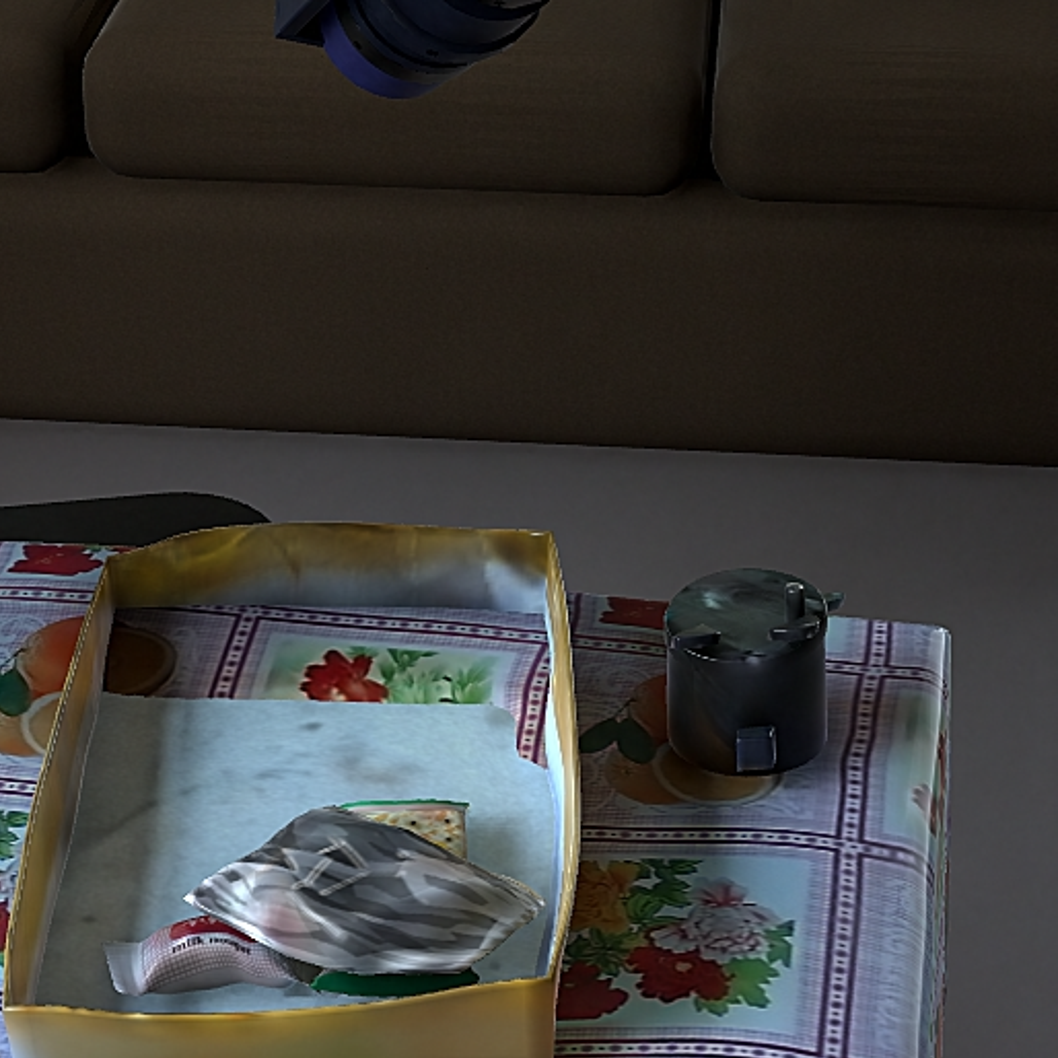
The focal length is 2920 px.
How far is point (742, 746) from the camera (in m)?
1.085
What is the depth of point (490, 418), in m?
2.918
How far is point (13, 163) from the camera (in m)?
2.846
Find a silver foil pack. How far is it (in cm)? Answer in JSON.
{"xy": [332, 861], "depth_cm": 100.3}
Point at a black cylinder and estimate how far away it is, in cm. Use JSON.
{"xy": [737, 700], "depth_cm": 108.9}
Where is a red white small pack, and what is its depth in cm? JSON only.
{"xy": [206, 947], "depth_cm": 99.8}
